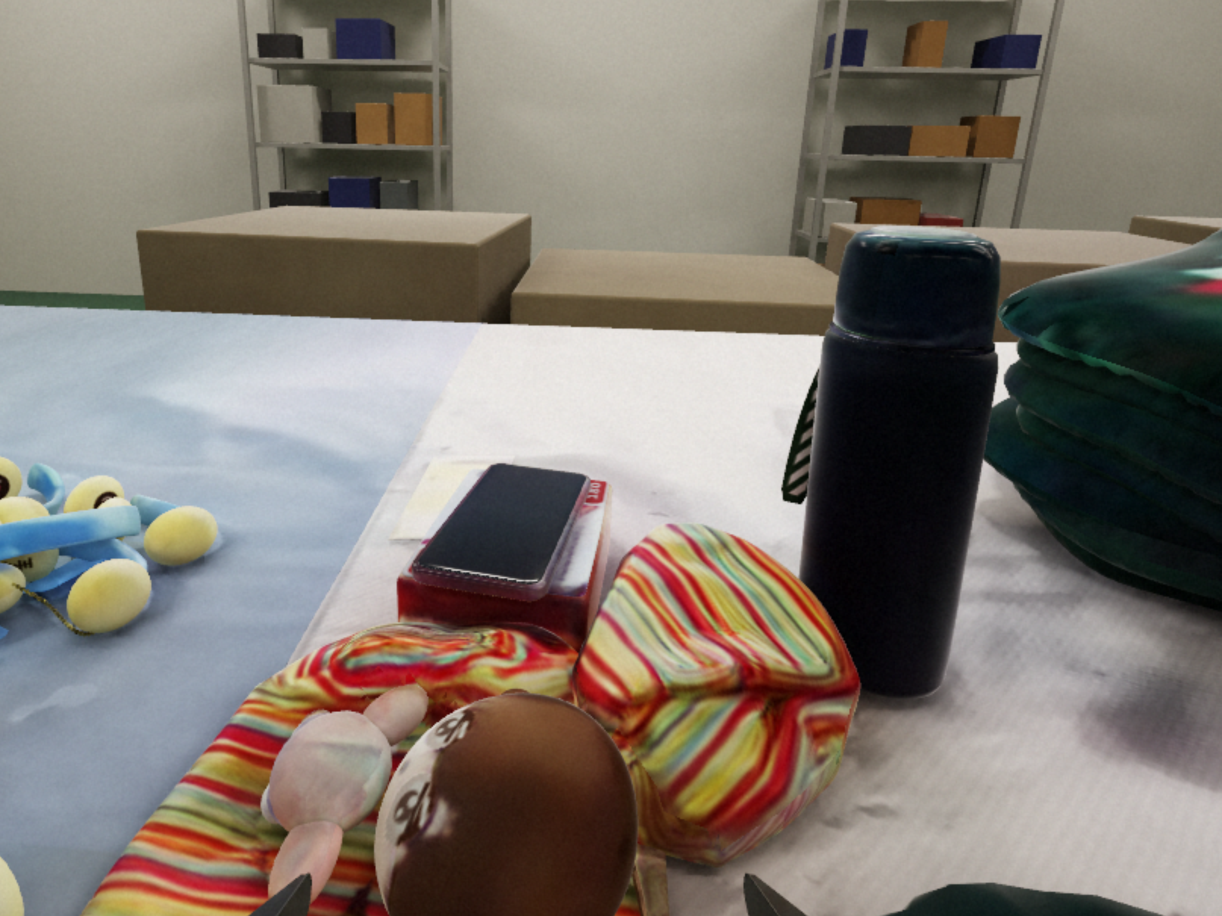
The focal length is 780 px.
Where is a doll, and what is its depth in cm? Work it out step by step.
Pixel: (517, 789)
Opposite edges: (283, 827), (637, 841)
Apparent size = √((637 - 283)² + (841 - 827)²) = 354 px
True size ≈ 13.2 cm
Distance from the camera = focal length × true size / apparent size = 780 × 13.2 / 354 = 29.1 cm
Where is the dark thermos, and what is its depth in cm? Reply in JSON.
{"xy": [882, 580], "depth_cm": 40.5}
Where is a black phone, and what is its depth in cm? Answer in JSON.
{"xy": [497, 548], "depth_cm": 43.8}
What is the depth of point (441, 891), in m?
0.253
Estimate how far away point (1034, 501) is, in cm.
57.4
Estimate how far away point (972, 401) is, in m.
0.373
